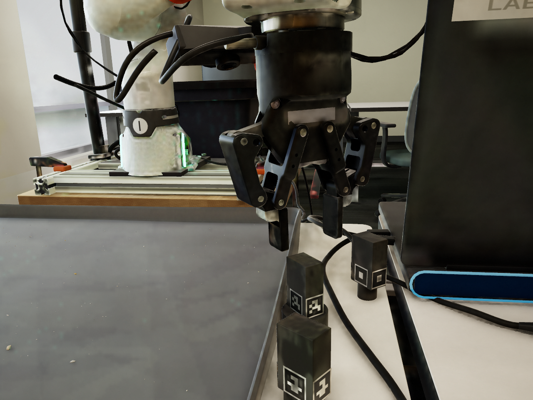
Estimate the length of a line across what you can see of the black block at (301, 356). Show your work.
True span: about 3.5 cm
Opposite edges: (277, 356), (331, 356)
Span in pixels = 331 - 277 = 54 px
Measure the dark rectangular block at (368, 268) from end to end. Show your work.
True span: about 7.0 cm
Opposite edges: (367, 300), (370, 232)
Span in pixels = sqrt((370 - 367)^2 + (300 - 232)^2) = 68 px
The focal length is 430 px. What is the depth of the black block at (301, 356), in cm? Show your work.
Distance from the camera = focal length * true span / span in pixels = 430 * 3.5 / 54 = 27.9 cm
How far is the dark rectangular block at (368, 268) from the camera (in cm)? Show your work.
Distance from the camera = focal length * true span / span in pixels = 430 * 7.0 / 68 = 44.3 cm
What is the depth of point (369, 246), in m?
0.419
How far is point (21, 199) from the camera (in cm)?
98.4
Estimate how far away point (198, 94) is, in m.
1.101
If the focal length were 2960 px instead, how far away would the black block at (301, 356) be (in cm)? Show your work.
Distance from the camera = focal length * true span / span in pixels = 2960 * 3.5 / 54 = 191.9 cm
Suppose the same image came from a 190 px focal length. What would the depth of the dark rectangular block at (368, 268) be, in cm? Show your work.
Distance from the camera = focal length * true span / span in pixels = 190 * 7.0 / 68 = 19.6 cm
